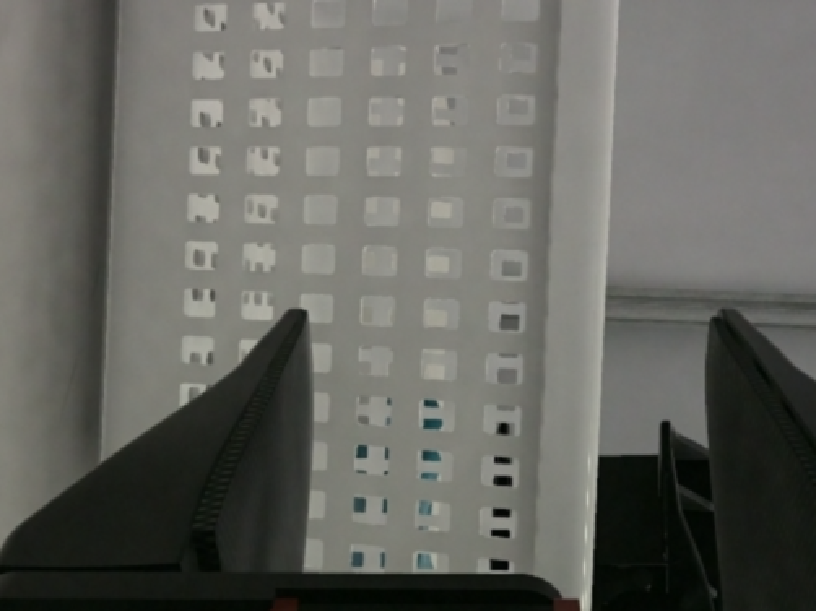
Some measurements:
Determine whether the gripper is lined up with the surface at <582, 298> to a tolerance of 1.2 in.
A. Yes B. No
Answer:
A.
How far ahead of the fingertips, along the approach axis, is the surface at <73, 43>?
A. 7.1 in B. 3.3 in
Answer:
B.
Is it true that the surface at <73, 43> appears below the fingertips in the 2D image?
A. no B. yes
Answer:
A.
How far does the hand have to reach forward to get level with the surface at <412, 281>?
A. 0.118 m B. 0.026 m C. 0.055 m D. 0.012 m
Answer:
C.
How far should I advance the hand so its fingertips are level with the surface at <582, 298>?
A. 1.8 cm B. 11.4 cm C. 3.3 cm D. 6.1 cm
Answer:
C.
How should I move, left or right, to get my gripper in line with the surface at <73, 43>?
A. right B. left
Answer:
B.
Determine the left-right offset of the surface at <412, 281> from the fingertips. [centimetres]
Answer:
left: 1.9 cm
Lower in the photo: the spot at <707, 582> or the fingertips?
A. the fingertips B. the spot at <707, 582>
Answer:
B.
